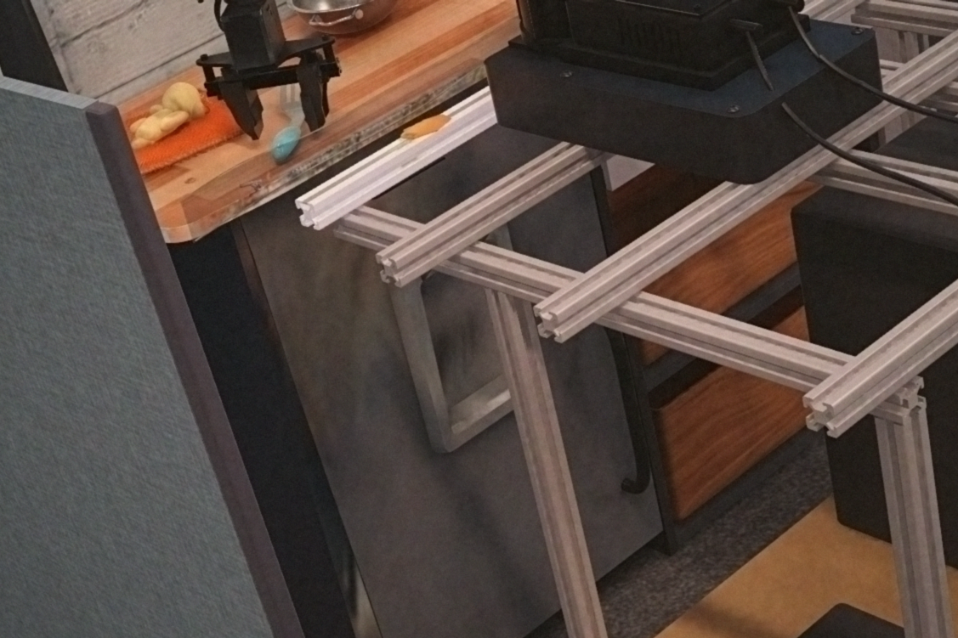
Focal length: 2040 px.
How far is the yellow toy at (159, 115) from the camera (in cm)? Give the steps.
Physical size ~ 5.8 cm
Edge pixels: (130, 131), (199, 95)
Apparent size = sqrt((199 - 130)**2 + (131 - 95)**2) = 78 px
Depth = focal length * physical size / apparent size = 2040 * 5.8 / 78 = 151.7 cm
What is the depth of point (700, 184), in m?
2.01
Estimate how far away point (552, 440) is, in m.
1.33
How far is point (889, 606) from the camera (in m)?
1.42
